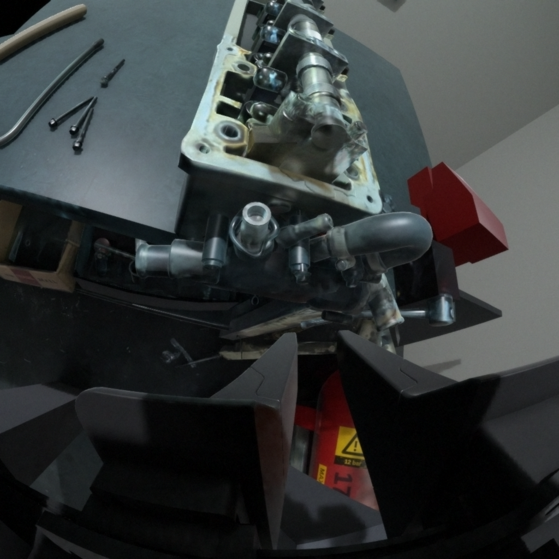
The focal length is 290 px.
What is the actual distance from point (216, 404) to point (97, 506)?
3.2 cm

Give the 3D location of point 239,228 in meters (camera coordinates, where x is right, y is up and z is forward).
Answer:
(-0.025, 0.032, 0.178)

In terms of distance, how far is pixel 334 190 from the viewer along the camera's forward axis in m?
0.175

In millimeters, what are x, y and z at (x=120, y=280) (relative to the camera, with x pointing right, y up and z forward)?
(-421, -4, 675)

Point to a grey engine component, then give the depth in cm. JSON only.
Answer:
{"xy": [243, 256], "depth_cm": 17.5}

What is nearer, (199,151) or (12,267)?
(199,151)

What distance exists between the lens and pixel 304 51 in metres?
0.158

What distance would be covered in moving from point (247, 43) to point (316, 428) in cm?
92.9

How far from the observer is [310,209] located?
7.61 inches

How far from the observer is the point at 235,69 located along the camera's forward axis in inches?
6.83

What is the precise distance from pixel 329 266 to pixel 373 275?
0.036m

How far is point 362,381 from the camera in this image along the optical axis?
7.5cm

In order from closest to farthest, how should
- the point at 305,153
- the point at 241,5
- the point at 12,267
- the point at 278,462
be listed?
the point at 278,462, the point at 305,153, the point at 241,5, the point at 12,267

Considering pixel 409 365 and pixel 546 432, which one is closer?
pixel 546 432

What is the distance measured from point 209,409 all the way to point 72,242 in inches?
32.18

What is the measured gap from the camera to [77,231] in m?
0.643

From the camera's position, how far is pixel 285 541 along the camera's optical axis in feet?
0.674

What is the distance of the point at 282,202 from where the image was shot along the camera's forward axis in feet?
0.588
